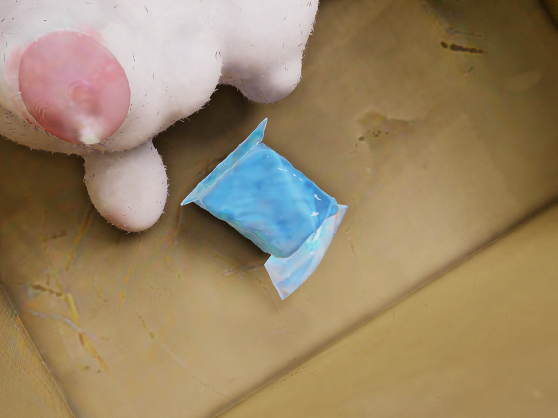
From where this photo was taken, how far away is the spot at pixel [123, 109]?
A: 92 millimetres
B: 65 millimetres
A
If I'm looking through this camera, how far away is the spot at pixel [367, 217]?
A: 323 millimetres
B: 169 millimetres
B
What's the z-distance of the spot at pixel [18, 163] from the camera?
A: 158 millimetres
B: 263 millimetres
A
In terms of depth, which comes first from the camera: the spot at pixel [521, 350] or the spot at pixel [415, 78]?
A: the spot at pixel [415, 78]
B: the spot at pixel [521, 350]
B
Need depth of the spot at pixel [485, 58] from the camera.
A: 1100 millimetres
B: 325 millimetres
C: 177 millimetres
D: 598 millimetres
C
